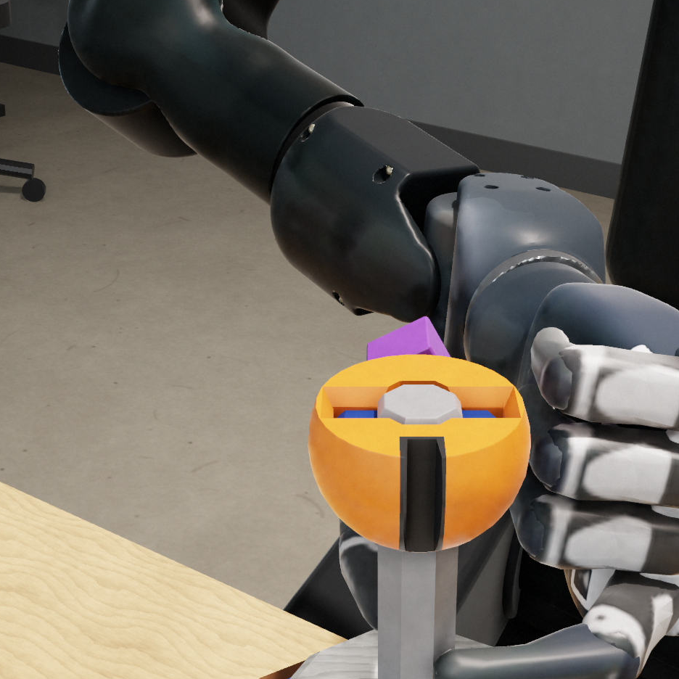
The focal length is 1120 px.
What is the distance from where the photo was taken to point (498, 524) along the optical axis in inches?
27.55

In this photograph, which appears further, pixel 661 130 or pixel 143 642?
pixel 661 130

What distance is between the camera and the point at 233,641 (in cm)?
45.5

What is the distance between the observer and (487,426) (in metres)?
0.229

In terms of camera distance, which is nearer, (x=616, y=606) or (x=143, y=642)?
(x=616, y=606)

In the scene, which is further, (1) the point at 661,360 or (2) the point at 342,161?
(2) the point at 342,161

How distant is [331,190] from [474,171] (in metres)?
0.066

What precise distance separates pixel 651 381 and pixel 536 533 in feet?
0.155

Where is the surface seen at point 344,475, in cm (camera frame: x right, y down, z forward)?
(0.1, 2.7, 22.6)

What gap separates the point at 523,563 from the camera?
0.747 metres

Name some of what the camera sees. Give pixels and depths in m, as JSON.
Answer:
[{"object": "orange rounded hub", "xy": [442, 475], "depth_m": 0.220}]

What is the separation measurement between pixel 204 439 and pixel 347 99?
1.405 m

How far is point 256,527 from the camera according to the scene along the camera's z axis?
1.648m

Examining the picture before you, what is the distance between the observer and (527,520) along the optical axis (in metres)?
0.281

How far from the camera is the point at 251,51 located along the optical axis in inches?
19.96

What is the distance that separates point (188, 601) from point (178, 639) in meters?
0.024

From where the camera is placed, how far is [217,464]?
179.3 centimetres

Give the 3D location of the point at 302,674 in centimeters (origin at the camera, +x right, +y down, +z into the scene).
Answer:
(-1.0, 8.6, 28.9)
